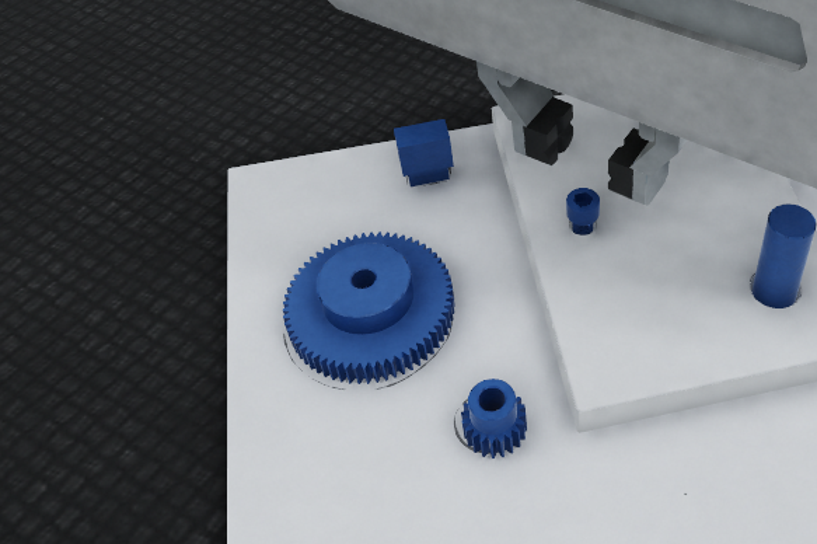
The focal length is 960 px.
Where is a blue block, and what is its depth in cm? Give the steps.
Position in the image: (433, 147)
Endpoints: (399, 158), (451, 148)
Apparent size = sqrt((451 - 399)**2 + (158 - 148)**2) = 53 px
Physical size ~ 2.1 cm
Depth = focal length * physical size / apparent size = 960 * 2.1 / 53 = 38.0 cm
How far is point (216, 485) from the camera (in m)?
0.312
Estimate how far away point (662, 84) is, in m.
0.267
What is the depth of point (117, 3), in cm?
49.8
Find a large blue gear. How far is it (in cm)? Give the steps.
Position in the image: (374, 293)
Endpoints: (284, 321), (453, 293)
Apparent size = sqrt((453 - 284)**2 + (321 - 293)**2) = 171 px
Physical size ~ 6.0 cm
Depth = focal length * physical size / apparent size = 960 * 6.0 / 171 = 33.7 cm
